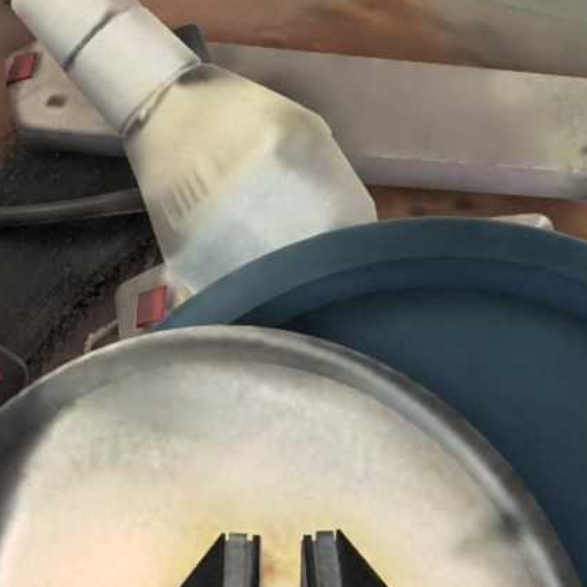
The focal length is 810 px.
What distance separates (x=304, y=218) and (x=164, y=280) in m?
0.07

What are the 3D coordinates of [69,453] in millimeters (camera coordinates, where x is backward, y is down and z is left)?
(-149, 29, 41)

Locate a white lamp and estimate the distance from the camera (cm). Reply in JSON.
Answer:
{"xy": [241, 146], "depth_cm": 23.2}

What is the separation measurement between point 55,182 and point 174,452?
0.19 m

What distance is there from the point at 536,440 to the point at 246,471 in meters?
0.06

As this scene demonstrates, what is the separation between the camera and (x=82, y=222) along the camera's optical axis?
0.31 metres

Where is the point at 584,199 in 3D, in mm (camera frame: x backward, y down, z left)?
(-331, -38, -118)

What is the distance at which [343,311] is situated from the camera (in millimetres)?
174

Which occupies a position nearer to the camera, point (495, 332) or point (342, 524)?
point (342, 524)

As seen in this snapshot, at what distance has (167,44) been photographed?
0.25 meters

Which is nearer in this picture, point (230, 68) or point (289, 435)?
point (289, 435)

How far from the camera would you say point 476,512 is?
0.15 metres

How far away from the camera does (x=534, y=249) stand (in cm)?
16.7

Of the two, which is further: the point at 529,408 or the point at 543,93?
the point at 543,93

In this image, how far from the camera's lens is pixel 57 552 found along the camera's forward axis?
5.64 inches

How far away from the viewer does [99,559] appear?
5.64 inches

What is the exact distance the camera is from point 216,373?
155 millimetres
